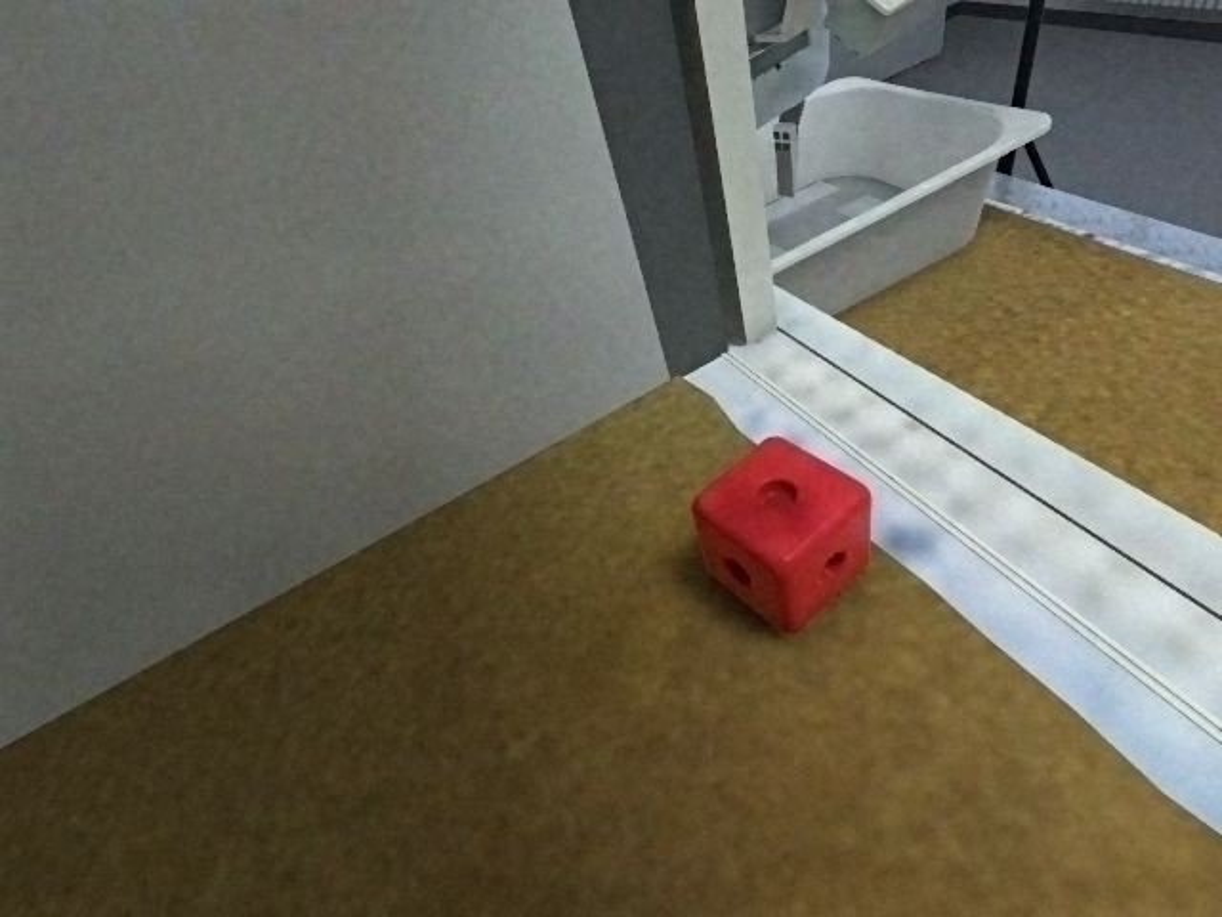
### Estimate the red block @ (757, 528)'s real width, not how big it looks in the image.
Looks like 4.5 cm.

